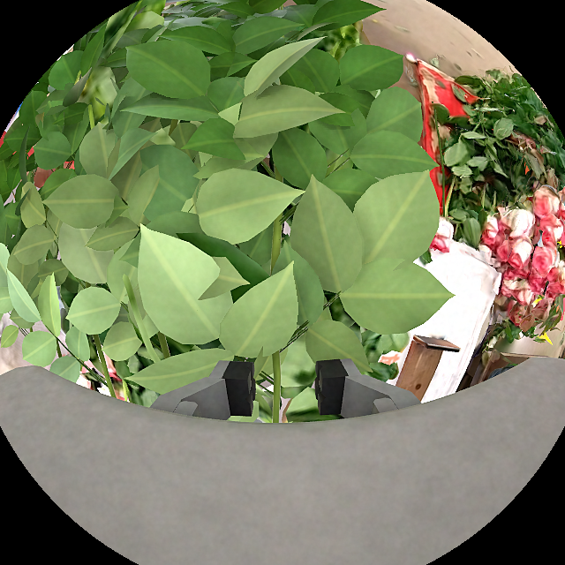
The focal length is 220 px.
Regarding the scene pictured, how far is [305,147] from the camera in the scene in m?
0.09

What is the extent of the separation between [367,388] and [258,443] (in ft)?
0.14

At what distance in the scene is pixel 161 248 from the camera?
7.5 centimetres

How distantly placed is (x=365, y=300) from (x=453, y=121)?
1.624ft

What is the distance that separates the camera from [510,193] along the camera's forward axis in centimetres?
22.7

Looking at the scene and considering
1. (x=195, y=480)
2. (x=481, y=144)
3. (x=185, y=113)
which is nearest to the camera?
(x=195, y=480)

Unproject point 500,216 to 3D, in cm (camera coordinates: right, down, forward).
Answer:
(38.6, -11.7, 23.6)

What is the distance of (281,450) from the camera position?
0.03m

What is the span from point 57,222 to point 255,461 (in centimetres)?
17.5

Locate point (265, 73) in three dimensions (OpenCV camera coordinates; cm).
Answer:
(-0.8, -9.9, 7.0)

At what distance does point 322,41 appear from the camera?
131 millimetres

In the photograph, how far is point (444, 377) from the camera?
1.089ft

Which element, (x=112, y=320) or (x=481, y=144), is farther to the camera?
(x=481, y=144)

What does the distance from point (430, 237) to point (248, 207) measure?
71 mm

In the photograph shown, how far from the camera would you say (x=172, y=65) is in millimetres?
54

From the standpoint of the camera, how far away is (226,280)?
0.278 feet

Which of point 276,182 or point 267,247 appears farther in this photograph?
point 267,247

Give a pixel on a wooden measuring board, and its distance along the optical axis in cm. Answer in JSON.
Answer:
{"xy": [417, 364], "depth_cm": 31.4}
